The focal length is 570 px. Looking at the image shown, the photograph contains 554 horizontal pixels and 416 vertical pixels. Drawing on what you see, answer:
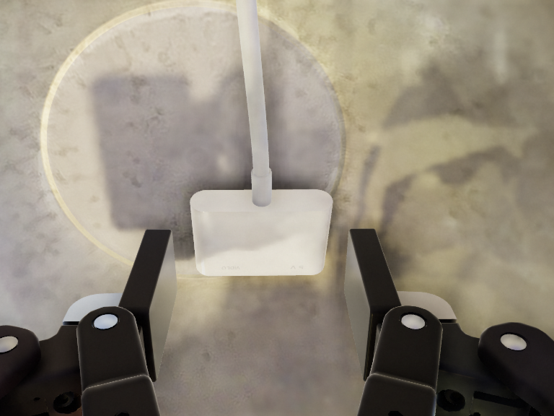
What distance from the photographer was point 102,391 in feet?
0.306

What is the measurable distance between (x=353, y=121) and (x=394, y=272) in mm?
46

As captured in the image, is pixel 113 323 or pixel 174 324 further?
pixel 174 324

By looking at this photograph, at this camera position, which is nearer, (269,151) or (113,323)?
(113,323)

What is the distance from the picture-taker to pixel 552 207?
13.4 centimetres

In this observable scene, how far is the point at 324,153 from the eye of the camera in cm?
16.0

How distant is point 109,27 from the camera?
13.6cm

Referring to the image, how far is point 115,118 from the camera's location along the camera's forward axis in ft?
0.485

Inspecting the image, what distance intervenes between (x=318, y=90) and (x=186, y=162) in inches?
1.59

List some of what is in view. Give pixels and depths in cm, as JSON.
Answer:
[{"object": "white adapter", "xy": [235, 227], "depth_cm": 15.2}]

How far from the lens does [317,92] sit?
0.150 metres

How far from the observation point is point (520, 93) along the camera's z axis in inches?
5.03

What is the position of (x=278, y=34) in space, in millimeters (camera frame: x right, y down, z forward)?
(0, -43, 142)

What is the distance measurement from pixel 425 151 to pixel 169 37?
71mm

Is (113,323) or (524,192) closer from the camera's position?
(113,323)

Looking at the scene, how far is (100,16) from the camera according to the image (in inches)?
5.29

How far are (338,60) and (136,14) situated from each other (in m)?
0.051

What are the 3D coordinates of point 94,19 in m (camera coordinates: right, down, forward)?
(-0.043, -0.045, 0.134)
